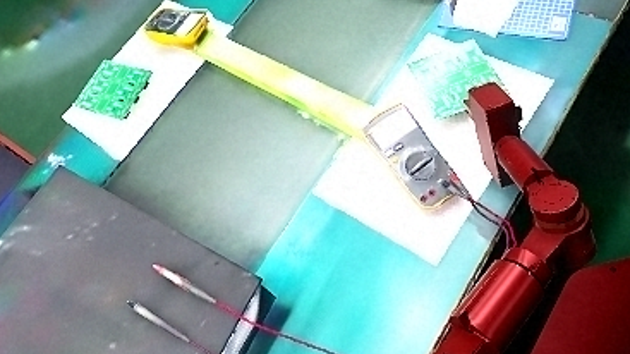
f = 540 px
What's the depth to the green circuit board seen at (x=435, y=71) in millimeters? 981
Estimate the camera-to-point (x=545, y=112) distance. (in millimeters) 930
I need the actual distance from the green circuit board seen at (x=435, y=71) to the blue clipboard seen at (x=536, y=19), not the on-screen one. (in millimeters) 227
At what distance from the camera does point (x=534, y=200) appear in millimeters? 682
